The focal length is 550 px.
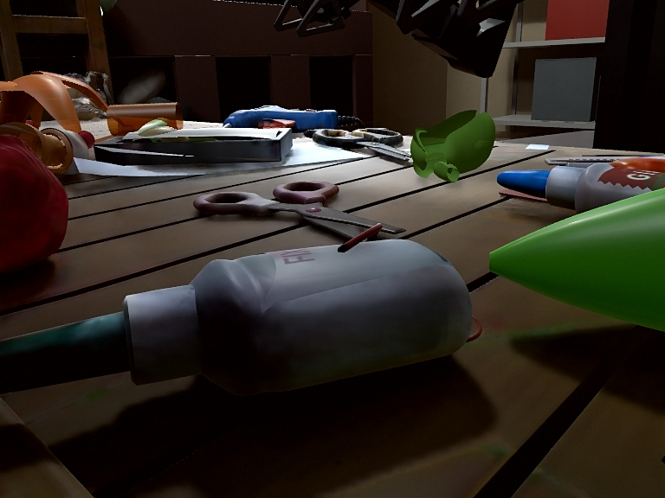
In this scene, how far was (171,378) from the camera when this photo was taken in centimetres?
11.9

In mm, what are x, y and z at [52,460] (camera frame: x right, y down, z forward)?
(-51, 38, 100)

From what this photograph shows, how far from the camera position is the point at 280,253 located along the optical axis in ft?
0.449

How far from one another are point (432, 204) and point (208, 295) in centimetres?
19.7

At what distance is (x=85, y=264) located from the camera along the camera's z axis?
218 millimetres

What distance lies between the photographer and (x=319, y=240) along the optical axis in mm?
238

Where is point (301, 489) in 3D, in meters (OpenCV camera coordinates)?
(-0.005, 0.042, 0.097)

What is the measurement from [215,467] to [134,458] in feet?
0.054

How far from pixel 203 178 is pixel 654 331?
0.305m

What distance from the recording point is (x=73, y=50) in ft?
5.066

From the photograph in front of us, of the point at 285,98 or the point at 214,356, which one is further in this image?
the point at 285,98

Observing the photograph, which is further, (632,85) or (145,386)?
(632,85)

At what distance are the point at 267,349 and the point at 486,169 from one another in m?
0.311

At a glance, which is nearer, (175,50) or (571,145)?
(571,145)

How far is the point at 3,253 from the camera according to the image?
18.9cm

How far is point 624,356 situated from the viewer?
5.94 inches

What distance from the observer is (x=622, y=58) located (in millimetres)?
1045
